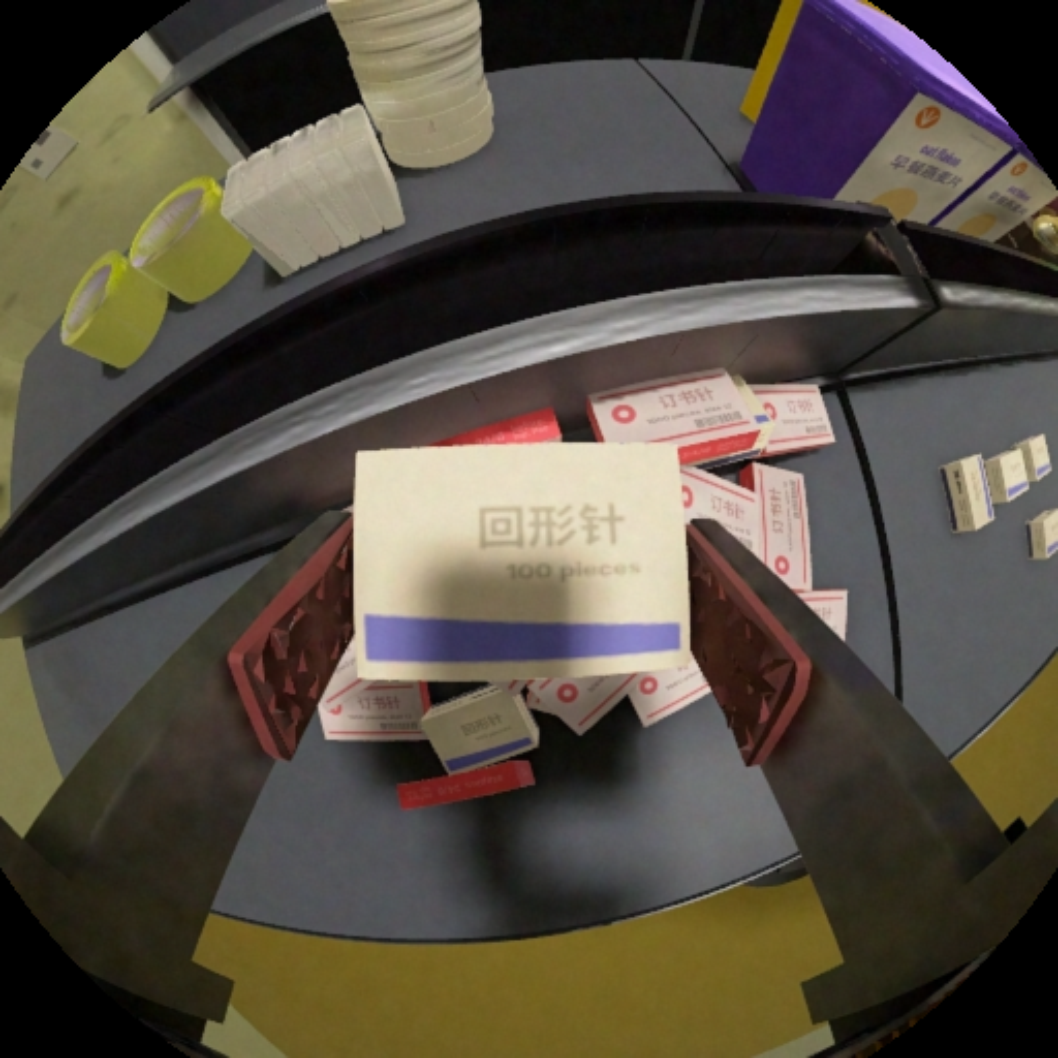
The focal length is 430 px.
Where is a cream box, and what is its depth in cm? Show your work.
Position in the image: (428, 550)
Endpoints: (353, 566), (685, 556)
Apparent size = √((685 - 353)² + (566 - 556)²) = 332 px
Actual size ≈ 5.2 cm
Depth = focal length · actual size / apparent size = 430 · 5.2 / 332 = 6.7 cm
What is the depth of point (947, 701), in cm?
21.5
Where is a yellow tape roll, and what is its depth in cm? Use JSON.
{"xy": [116, 296], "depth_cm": 20.0}
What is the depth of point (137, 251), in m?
0.192
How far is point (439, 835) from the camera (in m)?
0.230
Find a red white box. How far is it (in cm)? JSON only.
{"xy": [662, 408], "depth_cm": 17.3}
